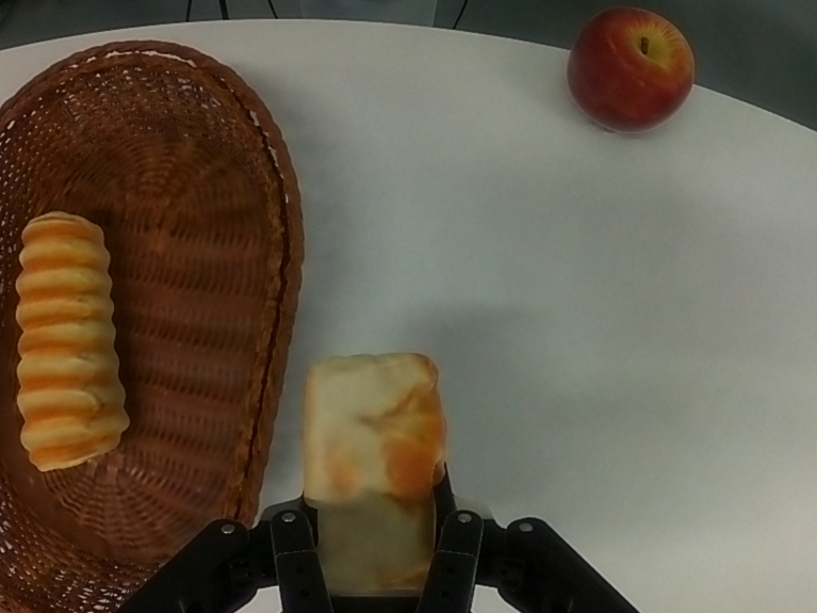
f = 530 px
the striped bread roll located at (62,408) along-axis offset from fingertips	5.5 cm
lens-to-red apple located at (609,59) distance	24.3 cm
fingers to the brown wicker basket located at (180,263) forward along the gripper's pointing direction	12.8 cm
